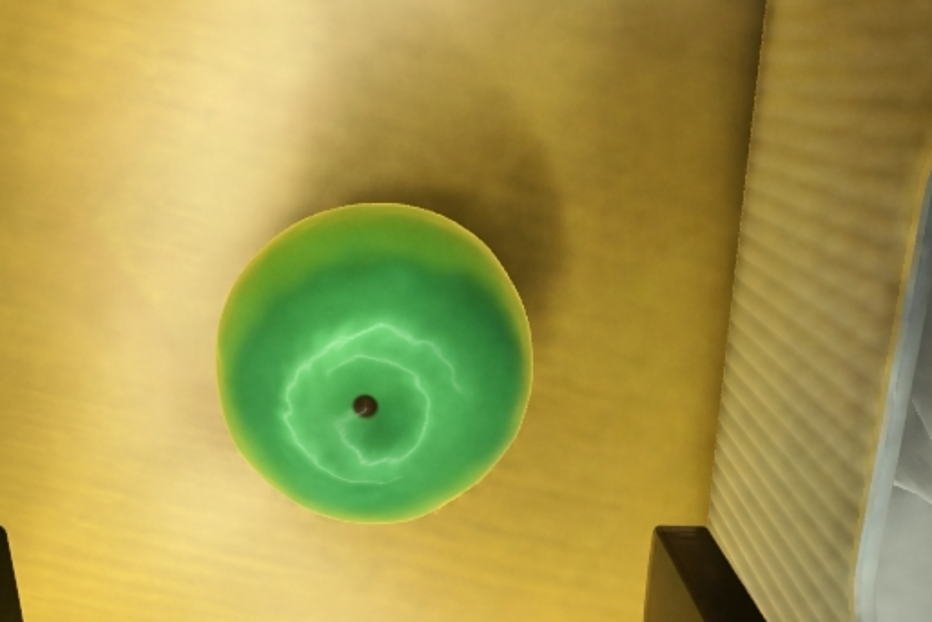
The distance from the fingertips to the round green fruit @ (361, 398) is 0.059 metres.
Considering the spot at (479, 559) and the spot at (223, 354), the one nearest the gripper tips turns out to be the spot at (223, 354).
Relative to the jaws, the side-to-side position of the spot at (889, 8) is 0.097 metres right.
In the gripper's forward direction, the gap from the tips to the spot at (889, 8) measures 0.053 metres.
